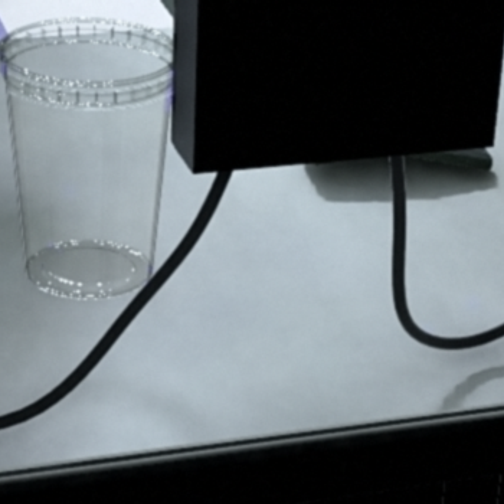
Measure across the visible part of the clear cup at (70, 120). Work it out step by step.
Actual span ≈ 15.6 cm
Edges: (63, 296), (75, 17)
Apparent span = √((75 - 63)² + (296 - 17)²) = 279 px
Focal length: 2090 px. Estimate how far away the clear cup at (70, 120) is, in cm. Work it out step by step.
Depth = focal length × actual span / apparent span = 2090 × 15.6 / 279 = 116.9 cm
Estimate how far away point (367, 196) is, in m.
1.299
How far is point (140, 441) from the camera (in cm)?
103.4
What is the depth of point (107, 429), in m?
1.042
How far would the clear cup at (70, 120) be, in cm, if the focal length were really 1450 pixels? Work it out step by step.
Depth = focal length × actual span / apparent span = 1450 × 15.6 / 279 = 81.1 cm
